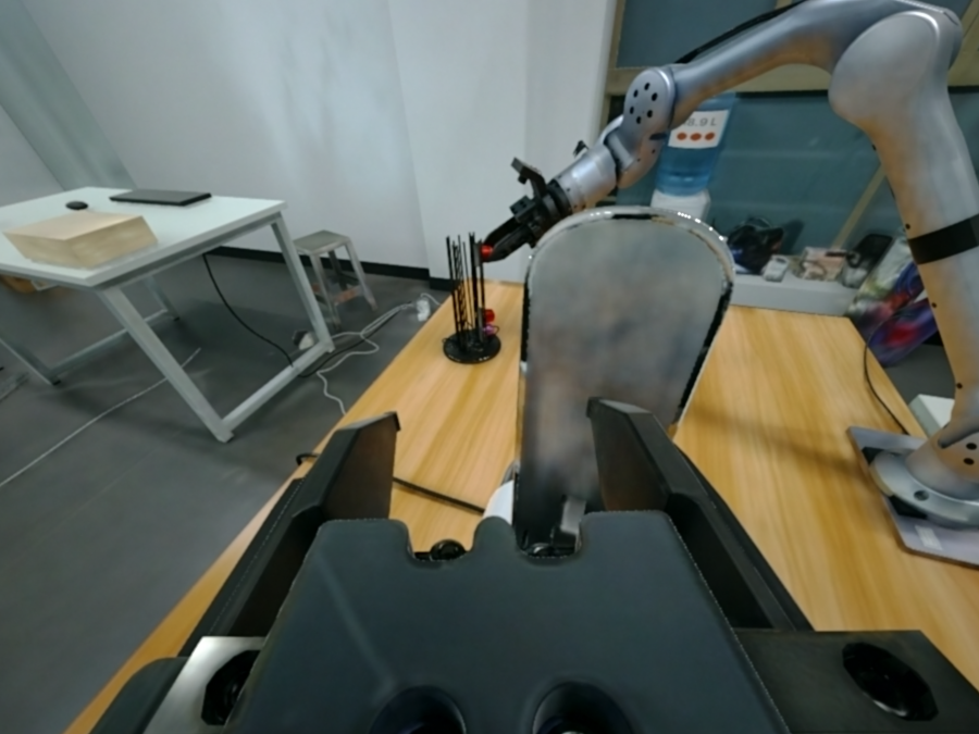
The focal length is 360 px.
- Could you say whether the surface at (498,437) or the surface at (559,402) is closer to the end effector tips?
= surface at (559,402)
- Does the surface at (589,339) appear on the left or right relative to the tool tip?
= right
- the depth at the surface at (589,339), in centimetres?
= 10.9
